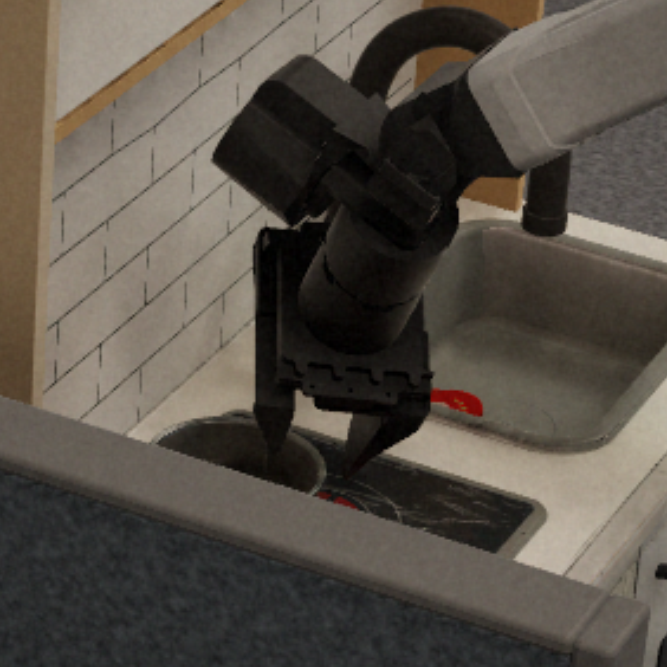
Range to point (322,192)? ~1.87 metres
distance from camera to point (644,386)? ~2.18 metres
I want to know how far point (157,83) is from the camera. ~2.01 metres
From where this photo was taken, how far away is point (552,374)? ~2.32 metres
From the camera, how far is point (289,13)? ~2.15 metres
What's the spatial distance between point (157,83) and point (322,192)? ~0.17 metres
Distance of point (292,39) from the lens? ~2.16 metres
